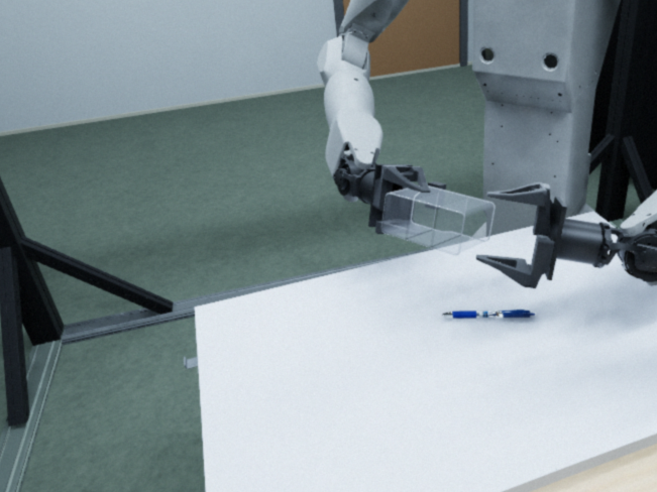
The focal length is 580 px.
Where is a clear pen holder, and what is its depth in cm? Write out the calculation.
Position in the image: (431, 214)
Edge pixels: (383, 205), (490, 232)
Span in the image = √((490 − 383)² + (232 − 205)²) = 110 px
True span ≈ 15.9 cm
Distance from the camera = focal length × true span ÷ span in the image = 580 × 15.9 ÷ 110 = 83.8 cm
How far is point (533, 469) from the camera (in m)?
0.69
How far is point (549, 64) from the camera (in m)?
1.09
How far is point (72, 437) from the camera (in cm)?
156.5
